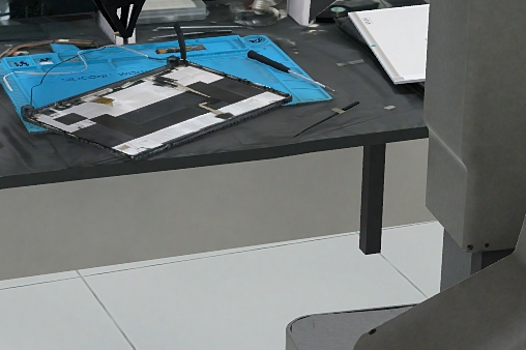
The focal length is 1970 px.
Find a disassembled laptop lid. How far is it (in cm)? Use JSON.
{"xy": [167, 103], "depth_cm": 284.7}
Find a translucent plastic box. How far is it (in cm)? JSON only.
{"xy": [161, 8], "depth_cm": 319.6}
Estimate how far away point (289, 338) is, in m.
2.725
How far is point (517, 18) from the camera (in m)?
2.385
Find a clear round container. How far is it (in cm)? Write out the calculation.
Position in the image: (239, 15)
Edge pixels: (233, 15), (278, 15)
Span in pixels = 278 - 233 = 45 px
Actual span ~ 7.4 cm
Distance = focal length * actual span / span in pixels = 1970 * 7.4 / 45 = 324.0 cm
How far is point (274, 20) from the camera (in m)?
3.201
